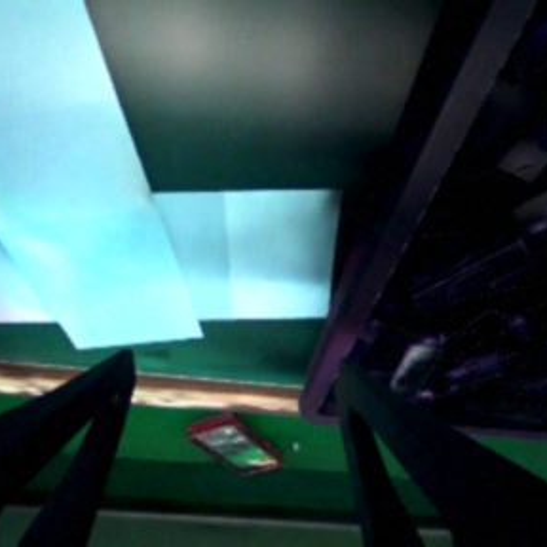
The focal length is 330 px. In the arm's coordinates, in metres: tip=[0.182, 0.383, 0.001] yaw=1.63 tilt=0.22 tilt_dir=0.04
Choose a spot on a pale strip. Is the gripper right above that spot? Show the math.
Pale strip: pixel (280, 232)
Going straight down, the gripper lands at: (244, 239)
Offset right in the image ≈ 0.018 m
Offset up in the image ≈ 0.006 m
Image right, in the arm's axes = (cos(yaw), sin(yaw)) = (cos(1.63), sin(1.63)) = (-0.059, 0.998)
Image up, in the arm's axes = (-sin(yaw), cos(yaw)) = (-0.998, -0.059)
Move = offset right · image right + offset up · image up = 0.018 · (-0.059, 0.998) + 0.006 · (-0.998, -0.059) = (-0.007, 0.018) m
New position = tip + move = (0.182, 0.383) + (-0.007, 0.018) = (0.175, 0.401) m
Distance to move = √((-0.007)² + 0.018²) = 0.019 m
Lined up (within 0.02 m)? 0.019 < 0.02, so yes
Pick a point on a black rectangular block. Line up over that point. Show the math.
Black rectangular block: pixel (418, 359)
Going straight down, the gripper lands at: (244, 239)
Offset right in the image ≈ 0.094 m
Offset up in the image ≈ -0.041 m
Image right, in the arm's axes = (cos(yaw), sin(yaw)) = (cos(1.63), sin(1.63)) = (-0.059, 0.998)
Image up, in the arm's axes = (-sin(yaw), cos(yaw)) = (-0.998, -0.059)
Move = offset right · image right + offset up · image up = 0.094 · (-0.059, 0.998) + (-0.041) · (-0.998, -0.059) = (0.035, 0.096) m
New position = tip + move = (0.182, 0.383) + (0.035, 0.096) = (0.217, 0.479) m
Distance to move = √(0.035² + 0.096²) = 0.102 m
Already lined up (within 0.02 m)? 0.102 ≥ 0.02, so no
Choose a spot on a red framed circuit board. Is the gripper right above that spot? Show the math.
Red framed circuit board: pixel (251, 447)
Going straight down, the gripper lands at: (244, 239)
Offset right in the image ≈ 0.018 m
Offset up in the image ≈ -0.251 m
Image right, in the arm's axes = (cos(yaw), sin(yaw)) = (cos(1.63), sin(1.63)) = (-0.059, 0.998)
Image up, in the arm's axes = (-sin(yaw), cos(yaw)) = (-0.998, -0.059)
Move = offset right · image right + offset up · image up = 0.018 · (-0.059, 0.998) + (-0.251) · (-0.998, -0.059) = (0.249, 0.033) m
New position = tip + move = (0.182, 0.383) + (0.249, 0.033) = (0.431, 0.416) m
Distance to move = √(0.249² + 0.033²) = 0.251 m
Lined up (within 0.02 m)? 0.251 ≥ 0.02, so no
